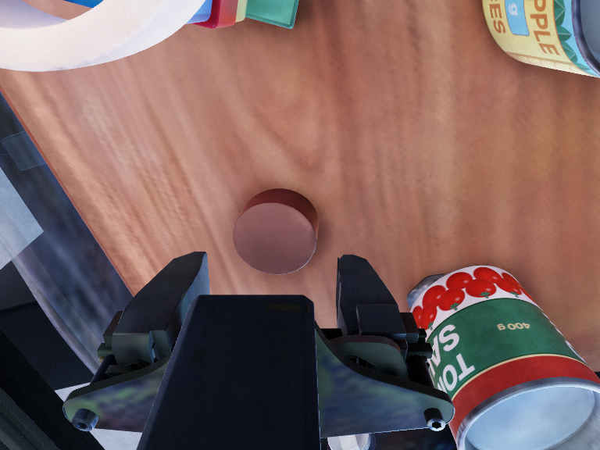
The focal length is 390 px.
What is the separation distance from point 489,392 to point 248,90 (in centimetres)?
16.1

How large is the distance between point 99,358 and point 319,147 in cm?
12.3

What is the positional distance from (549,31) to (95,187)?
196mm

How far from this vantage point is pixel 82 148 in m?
0.181

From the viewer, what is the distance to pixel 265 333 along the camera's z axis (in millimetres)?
78

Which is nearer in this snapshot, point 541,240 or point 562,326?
point 541,240

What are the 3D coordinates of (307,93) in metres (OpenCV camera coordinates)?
(0.003, -0.058, 0.170)

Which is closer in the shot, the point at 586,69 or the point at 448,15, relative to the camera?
the point at 586,69

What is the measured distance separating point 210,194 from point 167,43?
0.069 m

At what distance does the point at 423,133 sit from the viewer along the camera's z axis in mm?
180

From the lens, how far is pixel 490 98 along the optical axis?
172mm

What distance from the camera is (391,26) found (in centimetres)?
15.8

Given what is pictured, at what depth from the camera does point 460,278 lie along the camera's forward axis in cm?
21.0

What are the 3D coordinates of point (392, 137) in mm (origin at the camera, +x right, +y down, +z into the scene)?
(43, -41, 180)

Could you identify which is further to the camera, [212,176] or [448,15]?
[212,176]

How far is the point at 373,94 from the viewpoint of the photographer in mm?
171

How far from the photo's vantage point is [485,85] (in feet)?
0.557

